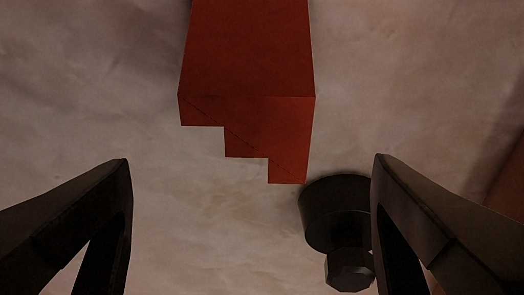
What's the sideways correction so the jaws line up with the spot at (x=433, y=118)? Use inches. right by 3.0 inches
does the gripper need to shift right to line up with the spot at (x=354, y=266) yes
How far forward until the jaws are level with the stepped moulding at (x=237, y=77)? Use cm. 3.3 centimeters
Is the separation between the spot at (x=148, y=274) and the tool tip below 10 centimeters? no
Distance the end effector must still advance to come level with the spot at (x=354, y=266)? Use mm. 63 millimeters
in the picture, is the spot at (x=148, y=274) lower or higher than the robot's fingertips lower
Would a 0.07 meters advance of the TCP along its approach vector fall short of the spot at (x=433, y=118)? yes
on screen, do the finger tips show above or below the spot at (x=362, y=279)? above
